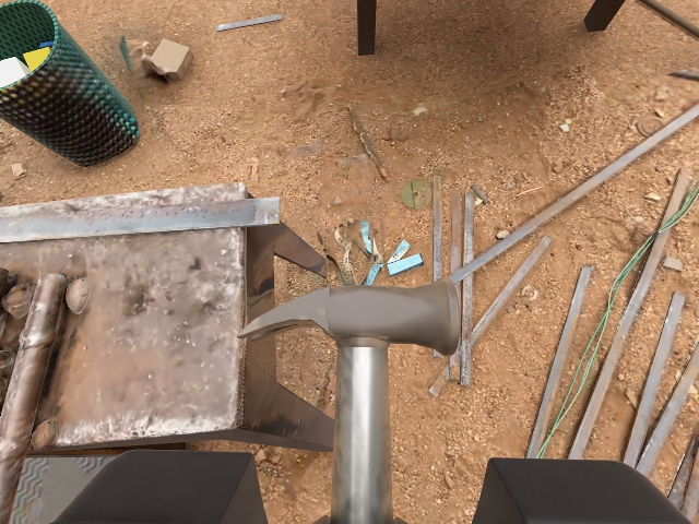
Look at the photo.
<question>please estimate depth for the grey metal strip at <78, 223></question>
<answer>The grey metal strip at <78, 223> sits about 22.7 centimeters away.</answer>
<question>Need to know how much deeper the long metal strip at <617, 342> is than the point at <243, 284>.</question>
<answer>38.3 centimeters.</answer>
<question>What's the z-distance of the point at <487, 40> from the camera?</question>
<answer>81.4 centimeters, roughly.</answer>
